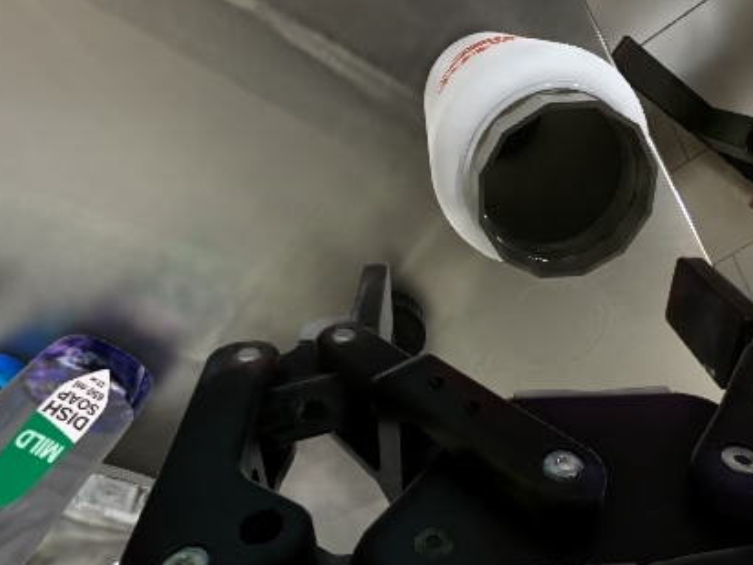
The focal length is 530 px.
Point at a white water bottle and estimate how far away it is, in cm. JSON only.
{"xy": [538, 123], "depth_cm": 38.7}
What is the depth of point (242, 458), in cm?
8.3
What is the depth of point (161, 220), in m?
0.417
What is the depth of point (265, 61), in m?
0.369
